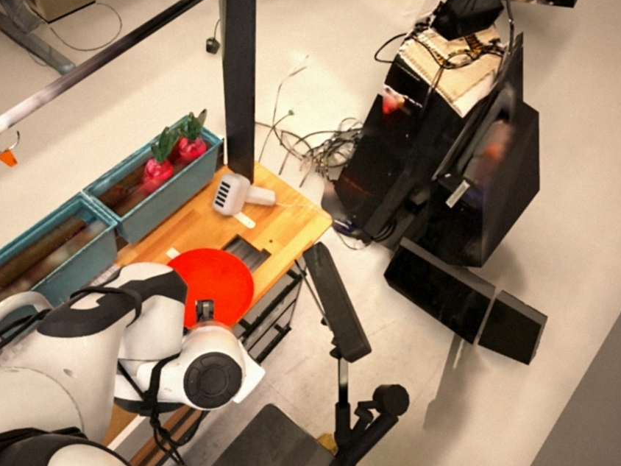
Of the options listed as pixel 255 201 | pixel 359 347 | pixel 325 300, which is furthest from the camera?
pixel 255 201

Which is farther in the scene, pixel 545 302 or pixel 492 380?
pixel 545 302

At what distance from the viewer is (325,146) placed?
2.070 metres

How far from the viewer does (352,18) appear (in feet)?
8.223

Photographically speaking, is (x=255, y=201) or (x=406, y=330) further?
(x=406, y=330)

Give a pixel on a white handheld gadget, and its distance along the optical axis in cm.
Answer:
(234, 193), 110.3 cm

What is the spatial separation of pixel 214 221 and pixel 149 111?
1.078m

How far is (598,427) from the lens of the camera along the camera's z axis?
1610 mm

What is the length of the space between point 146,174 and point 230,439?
0.831 meters

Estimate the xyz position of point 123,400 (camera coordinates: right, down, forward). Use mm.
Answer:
(-226, 203, 630)

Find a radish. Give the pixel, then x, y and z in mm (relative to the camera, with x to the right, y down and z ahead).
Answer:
(188, 145), at (-239, -171, 1036)

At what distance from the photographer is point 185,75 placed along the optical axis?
2.170 m

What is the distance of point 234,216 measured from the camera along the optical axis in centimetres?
116.5

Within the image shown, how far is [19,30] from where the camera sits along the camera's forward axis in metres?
2.129

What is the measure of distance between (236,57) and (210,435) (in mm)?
1028

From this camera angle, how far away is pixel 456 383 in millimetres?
1629

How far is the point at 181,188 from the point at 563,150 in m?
1.802

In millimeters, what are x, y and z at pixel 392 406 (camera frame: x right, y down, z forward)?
(113, 240, 716)

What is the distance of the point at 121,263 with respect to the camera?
1069 millimetres
